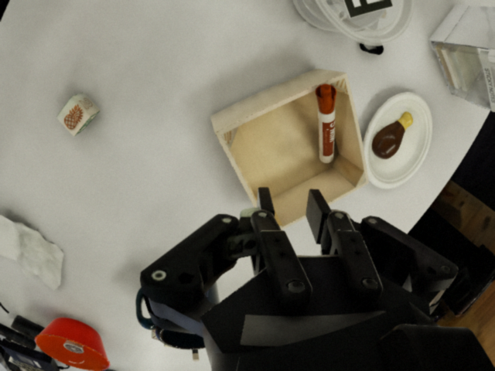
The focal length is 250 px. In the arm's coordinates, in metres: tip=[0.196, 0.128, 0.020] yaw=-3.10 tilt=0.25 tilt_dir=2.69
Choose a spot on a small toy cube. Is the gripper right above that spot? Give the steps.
Small toy cube: at (80, 119)
Going straight down, the gripper lands at: (250, 144)
Gap right in the picture ≈ -0.175 m
Gap up in the picture ≈ 0.048 m
Picture right, in the arm's axes = (cos(yaw), sin(yaw)) = (cos(-3.10), sin(-3.10)) = (-0.999, -0.042)
Picture up, in the arm's axes = (-sin(yaw), cos(yaw)) = (0.042, -0.999)
Move = gap right · picture right + gap up · picture up = -0.175 · (-0.999, -0.042) + 0.048 · (0.042, -0.999) = (0.177, -0.041) m
Goal = tip + move = (0.196, 0.128) + (0.177, -0.041) = (0.373, 0.087) m
Distance to move = √(0.177² + (-0.041)²) = 0.182 m
Lined up (within 0.02 m)? 0.182 ≥ 0.02, so no
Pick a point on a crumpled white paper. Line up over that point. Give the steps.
Crumpled white paper: at (27, 250)
Going straight down, the gripper lands at: (250, 144)
Gap right in the picture ≈ -0.338 m
Gap up in the picture ≈ -0.126 m
Picture right, in the arm's axes = (cos(yaw), sin(yaw)) = (cos(-3.10), sin(-3.10)) = (-0.999, -0.042)
Picture up, in the arm's axes = (-sin(yaw), cos(yaw)) = (0.042, -0.999)
Move = gap right · picture right + gap up · picture up = -0.338 · (-0.999, -0.042) + (-0.126) · (0.042, -0.999) = (0.332, 0.140) m
Goal = tip + move = (0.196, 0.128) + (0.332, 0.140) = (0.528, 0.268) m
Distance to move = √(0.332² + 0.140²) = 0.360 m
Lined up already (within 0.02 m)? 0.360 ≥ 0.02, so no
